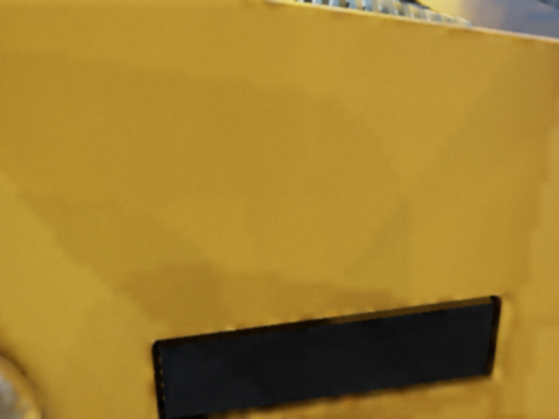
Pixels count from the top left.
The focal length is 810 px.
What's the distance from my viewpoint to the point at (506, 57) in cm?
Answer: I'd say 3 cm.
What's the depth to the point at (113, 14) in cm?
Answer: 3 cm or so.
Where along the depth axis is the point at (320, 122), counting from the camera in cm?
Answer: 3 cm or so.
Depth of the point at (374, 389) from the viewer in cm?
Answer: Approximately 4 cm.
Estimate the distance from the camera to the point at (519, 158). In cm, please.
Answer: 3 cm.
